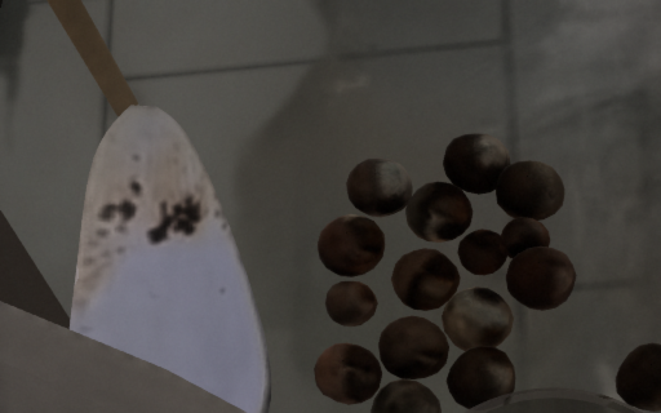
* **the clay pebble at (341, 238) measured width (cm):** 2.3
